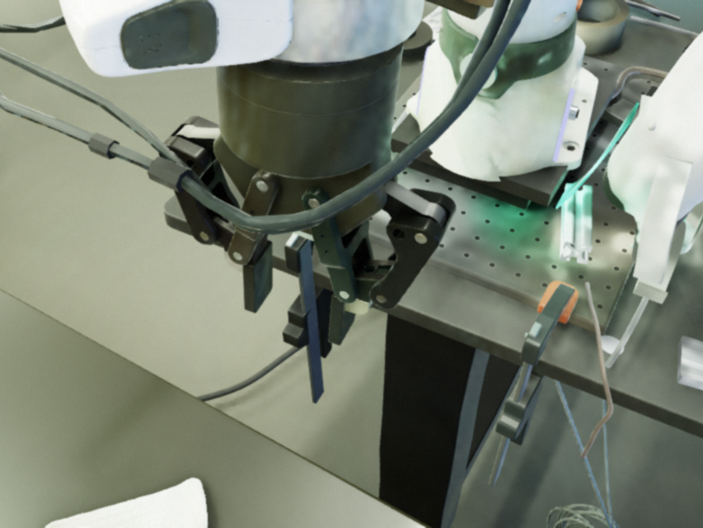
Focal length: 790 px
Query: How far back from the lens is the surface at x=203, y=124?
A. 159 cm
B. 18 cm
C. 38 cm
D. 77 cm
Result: C
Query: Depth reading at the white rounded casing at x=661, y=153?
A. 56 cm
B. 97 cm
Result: A
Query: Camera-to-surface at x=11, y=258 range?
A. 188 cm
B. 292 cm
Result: A
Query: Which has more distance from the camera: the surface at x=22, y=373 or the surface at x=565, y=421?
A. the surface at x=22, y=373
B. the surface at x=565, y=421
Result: B
